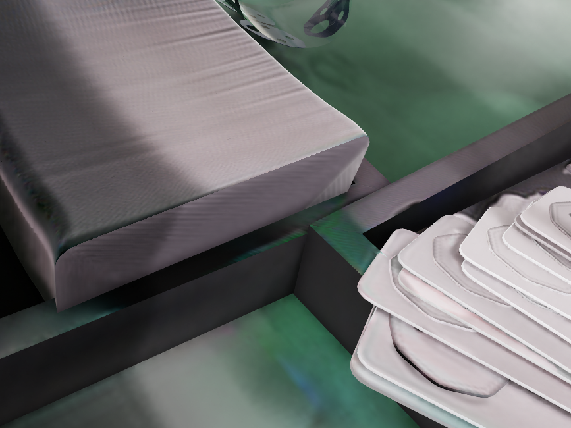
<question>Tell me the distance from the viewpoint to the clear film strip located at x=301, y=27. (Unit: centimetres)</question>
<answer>53.2</answer>
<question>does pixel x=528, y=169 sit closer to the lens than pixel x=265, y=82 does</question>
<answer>No.</answer>
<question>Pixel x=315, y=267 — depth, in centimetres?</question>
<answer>35.1</answer>
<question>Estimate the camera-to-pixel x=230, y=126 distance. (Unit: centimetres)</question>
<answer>33.5</answer>
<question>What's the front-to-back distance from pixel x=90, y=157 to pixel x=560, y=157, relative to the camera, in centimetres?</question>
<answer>16.3</answer>
